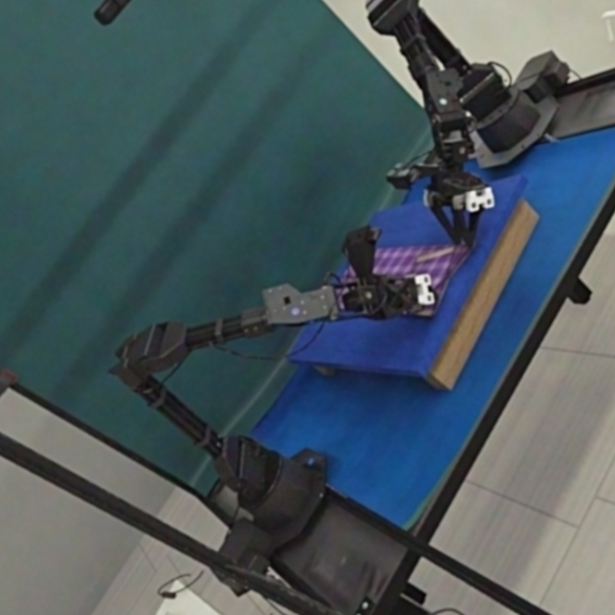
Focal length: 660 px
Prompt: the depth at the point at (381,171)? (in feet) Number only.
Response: 5.9

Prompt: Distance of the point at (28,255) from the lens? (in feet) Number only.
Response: 4.7

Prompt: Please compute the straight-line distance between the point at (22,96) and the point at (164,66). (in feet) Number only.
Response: 1.0

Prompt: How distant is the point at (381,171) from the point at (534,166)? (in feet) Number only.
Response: 1.6

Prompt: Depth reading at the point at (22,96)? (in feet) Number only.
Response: 4.6

